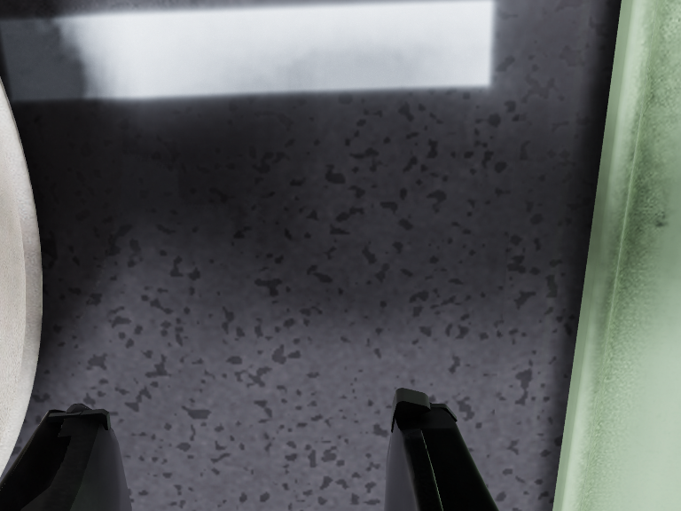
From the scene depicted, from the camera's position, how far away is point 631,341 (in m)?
0.182

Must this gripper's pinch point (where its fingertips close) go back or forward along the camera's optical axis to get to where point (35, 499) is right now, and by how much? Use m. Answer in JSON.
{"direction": "back", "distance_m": 0.022}

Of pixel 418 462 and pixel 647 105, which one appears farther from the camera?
pixel 647 105

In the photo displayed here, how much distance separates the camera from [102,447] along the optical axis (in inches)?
4.15

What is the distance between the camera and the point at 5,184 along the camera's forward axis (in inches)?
5.81

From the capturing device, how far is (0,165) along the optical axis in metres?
0.147

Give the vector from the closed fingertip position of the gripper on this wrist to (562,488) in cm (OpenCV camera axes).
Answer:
(5.4, 1.7, 6.5)

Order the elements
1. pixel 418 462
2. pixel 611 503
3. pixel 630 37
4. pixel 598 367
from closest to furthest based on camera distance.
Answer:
pixel 418 462
pixel 630 37
pixel 598 367
pixel 611 503

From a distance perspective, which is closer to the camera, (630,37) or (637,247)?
(630,37)

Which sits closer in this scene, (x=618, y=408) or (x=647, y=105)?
(x=647, y=105)

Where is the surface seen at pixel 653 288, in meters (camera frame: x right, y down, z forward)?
(0.058, 0.006, 0.177)

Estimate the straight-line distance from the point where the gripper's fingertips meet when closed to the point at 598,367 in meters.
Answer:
0.077

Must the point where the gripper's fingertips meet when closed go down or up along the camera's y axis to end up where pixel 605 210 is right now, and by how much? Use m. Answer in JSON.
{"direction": "up", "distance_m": 0.035}

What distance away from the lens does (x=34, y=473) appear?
0.322 feet

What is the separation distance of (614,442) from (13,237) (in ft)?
0.403

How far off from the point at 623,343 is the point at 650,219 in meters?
0.026

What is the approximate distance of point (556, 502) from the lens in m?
0.186

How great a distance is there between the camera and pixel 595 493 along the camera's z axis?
19.7 cm

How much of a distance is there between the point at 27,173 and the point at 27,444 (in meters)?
0.049

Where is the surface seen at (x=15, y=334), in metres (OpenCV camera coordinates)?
(-0.055, 0.013, 0.156)

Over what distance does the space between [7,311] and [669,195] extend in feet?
0.387

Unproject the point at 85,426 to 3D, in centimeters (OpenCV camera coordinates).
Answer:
(-2.9, 1.9, 10.5)

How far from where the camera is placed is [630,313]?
0.587 ft

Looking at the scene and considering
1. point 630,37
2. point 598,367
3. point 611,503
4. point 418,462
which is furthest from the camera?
point 611,503

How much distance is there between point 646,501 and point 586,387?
4.4 centimetres

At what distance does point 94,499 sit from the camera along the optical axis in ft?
0.330
